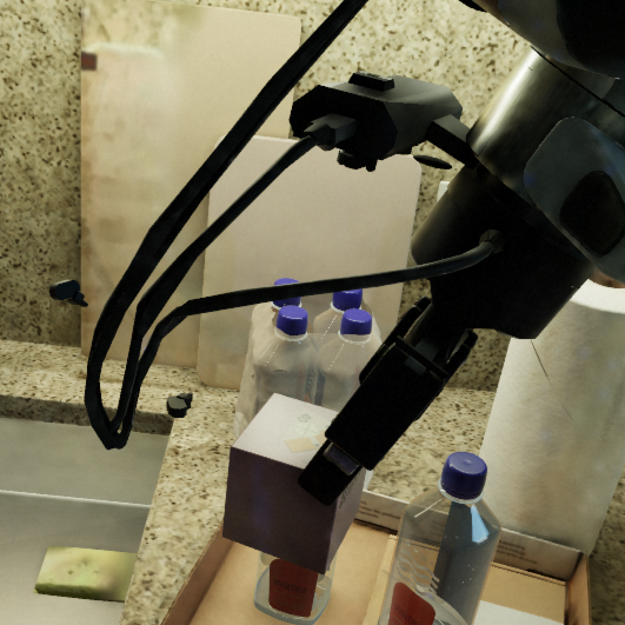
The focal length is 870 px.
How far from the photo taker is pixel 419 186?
0.95 meters

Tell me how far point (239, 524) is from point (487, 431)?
0.43 metres

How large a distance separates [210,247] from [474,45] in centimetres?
35.1

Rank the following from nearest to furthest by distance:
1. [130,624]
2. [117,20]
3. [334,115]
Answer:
1. [334,115]
2. [130,624]
3. [117,20]

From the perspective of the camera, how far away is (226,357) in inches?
40.20

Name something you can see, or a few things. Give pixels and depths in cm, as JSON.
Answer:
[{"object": "sponge", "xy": [61, 567], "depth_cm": 93.3}, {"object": "water bottle", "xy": [433, 534], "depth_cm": 61.3}]

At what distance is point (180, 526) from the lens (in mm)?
818

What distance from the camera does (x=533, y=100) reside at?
34.9 cm

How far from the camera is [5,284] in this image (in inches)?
40.98

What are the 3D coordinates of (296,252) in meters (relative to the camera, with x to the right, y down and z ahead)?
(-0.019, -0.067, 0.977)

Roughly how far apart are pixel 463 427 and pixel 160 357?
0.38m

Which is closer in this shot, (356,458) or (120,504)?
(356,458)

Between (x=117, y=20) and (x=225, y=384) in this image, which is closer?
(x=117, y=20)

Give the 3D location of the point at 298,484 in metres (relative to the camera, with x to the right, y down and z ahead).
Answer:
(-0.007, 0.086, 0.430)

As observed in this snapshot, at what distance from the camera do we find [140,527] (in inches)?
39.69

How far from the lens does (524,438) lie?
2.558 feet

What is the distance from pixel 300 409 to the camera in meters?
0.48

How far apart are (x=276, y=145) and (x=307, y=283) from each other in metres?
0.67
